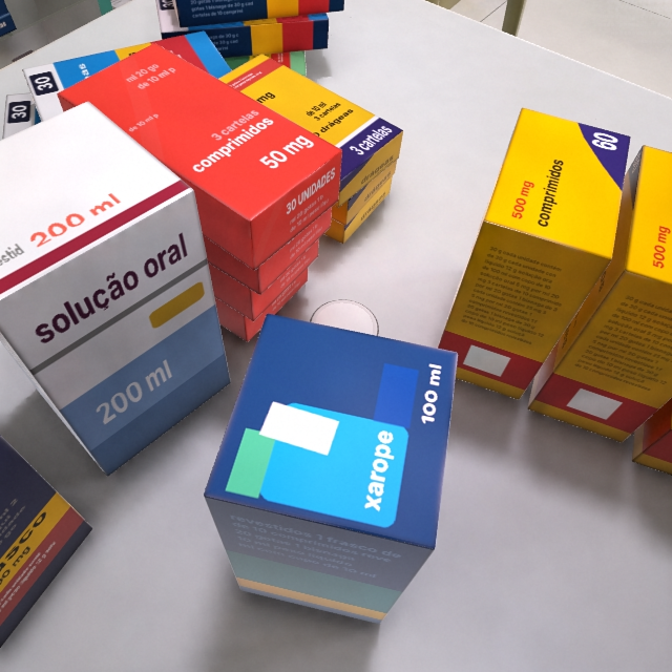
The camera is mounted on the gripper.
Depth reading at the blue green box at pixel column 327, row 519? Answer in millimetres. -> 158
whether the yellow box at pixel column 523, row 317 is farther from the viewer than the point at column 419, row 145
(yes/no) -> No.
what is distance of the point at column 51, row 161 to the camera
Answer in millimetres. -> 213
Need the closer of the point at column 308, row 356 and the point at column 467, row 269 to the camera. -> point at column 308, row 356
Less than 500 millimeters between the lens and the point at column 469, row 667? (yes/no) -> Yes.
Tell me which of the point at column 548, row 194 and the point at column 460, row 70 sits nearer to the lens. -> point at column 548, row 194
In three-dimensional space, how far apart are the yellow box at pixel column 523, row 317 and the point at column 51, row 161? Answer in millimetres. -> 205
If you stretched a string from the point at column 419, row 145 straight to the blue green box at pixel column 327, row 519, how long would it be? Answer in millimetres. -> 350
